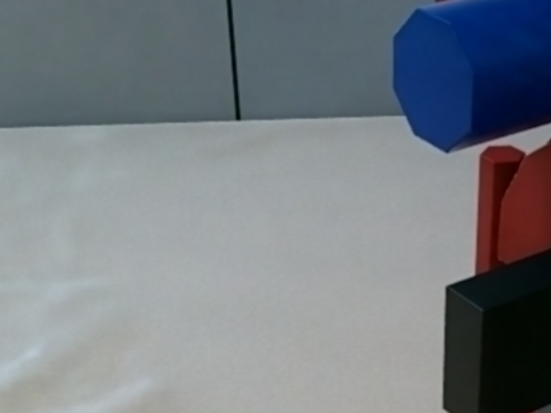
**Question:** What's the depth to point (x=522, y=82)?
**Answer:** Point (x=522, y=82) sits about 13 cm away.

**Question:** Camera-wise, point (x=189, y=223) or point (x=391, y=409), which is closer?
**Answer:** Point (x=391, y=409) sits closer.

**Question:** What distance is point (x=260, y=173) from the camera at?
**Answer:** That's 44 cm.

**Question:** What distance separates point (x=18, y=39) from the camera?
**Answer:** Roughly 49 cm.

